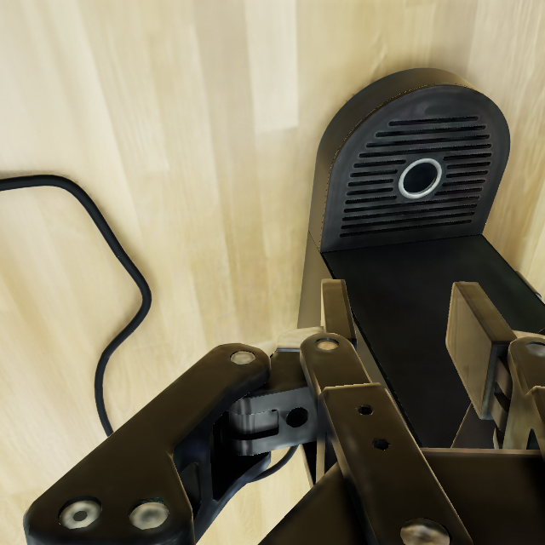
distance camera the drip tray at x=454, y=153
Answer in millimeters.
348 mm
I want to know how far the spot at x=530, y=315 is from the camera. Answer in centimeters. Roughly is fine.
34 cm
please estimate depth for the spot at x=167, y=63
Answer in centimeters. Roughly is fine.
30 cm
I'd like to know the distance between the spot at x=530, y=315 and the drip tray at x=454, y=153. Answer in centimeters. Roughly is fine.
11 cm
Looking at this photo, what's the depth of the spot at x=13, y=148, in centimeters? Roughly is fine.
31 cm
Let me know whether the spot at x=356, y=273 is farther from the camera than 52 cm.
No
